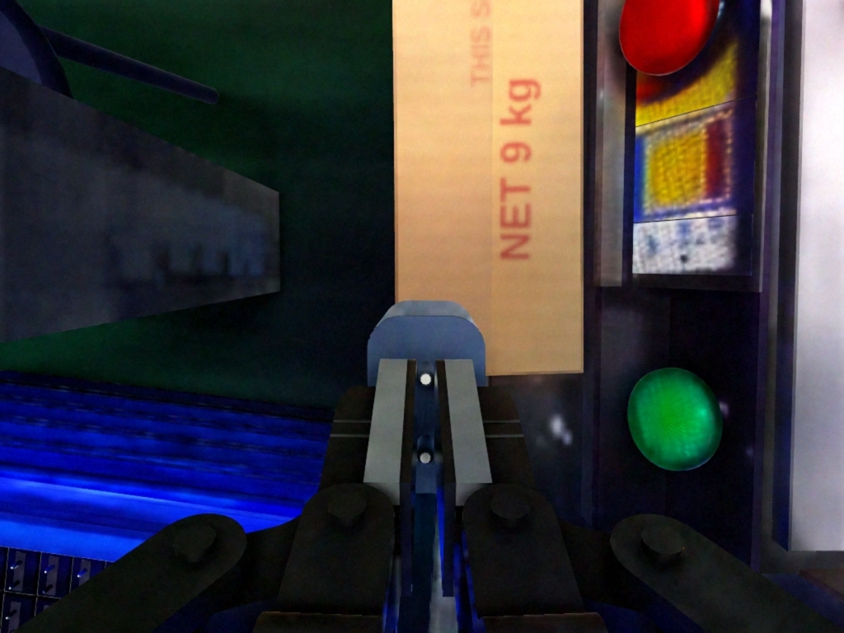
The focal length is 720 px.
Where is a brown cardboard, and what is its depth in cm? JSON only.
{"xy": [525, 245], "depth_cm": 30.5}
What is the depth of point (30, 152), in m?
0.39
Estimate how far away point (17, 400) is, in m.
0.87
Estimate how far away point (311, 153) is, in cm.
101.6
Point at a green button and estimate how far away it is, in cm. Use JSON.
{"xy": [686, 431], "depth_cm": 26.2}
